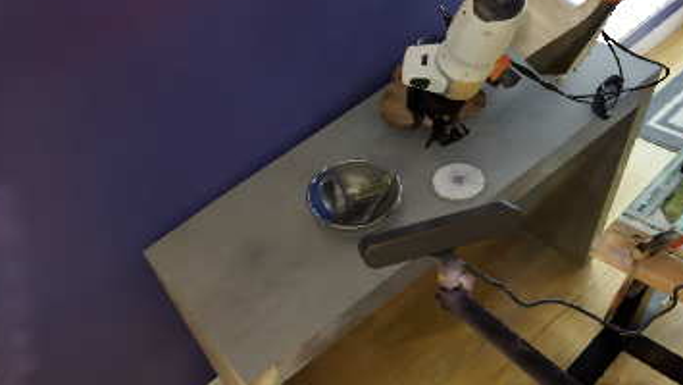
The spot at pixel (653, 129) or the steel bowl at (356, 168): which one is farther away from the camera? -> spot at pixel (653, 129)
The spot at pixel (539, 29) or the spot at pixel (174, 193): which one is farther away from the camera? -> spot at pixel (174, 193)
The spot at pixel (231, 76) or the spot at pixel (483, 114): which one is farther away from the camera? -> spot at pixel (483, 114)
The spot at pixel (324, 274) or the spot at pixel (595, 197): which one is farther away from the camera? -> spot at pixel (595, 197)
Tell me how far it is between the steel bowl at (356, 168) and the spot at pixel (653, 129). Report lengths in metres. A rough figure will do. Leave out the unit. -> 1.6
